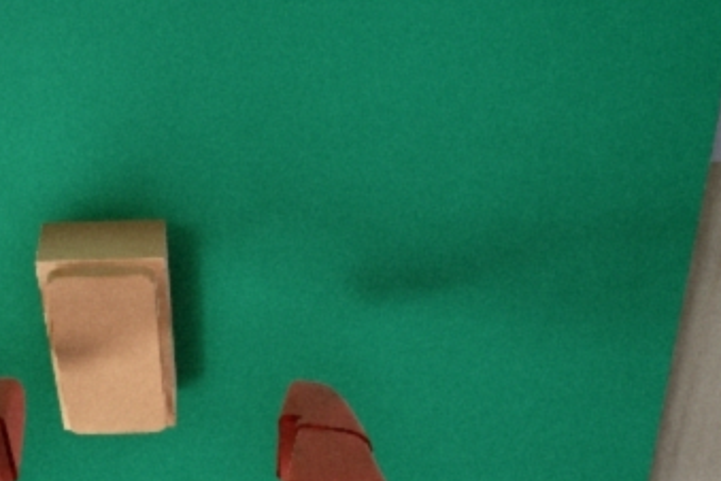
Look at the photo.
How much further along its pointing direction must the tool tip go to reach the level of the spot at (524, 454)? 2 cm
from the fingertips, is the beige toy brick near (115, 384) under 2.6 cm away Yes
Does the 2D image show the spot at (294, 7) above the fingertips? Yes
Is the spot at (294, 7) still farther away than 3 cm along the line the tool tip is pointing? No
